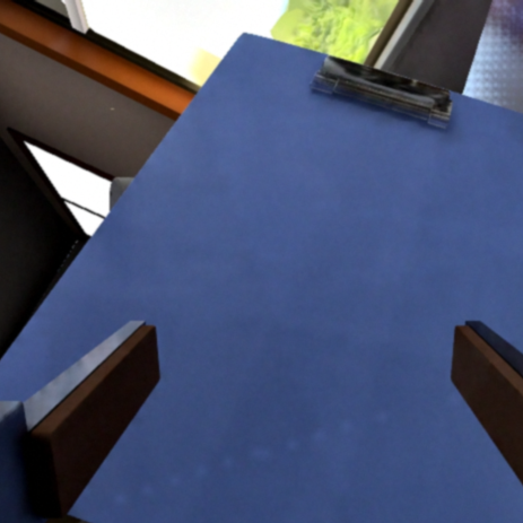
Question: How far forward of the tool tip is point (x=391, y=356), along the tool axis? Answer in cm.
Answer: 9 cm

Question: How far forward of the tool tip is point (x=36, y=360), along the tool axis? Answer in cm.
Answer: 7 cm

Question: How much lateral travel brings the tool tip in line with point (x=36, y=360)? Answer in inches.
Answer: Left: 5 in

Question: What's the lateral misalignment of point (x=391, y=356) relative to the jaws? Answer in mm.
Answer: Right: 42 mm

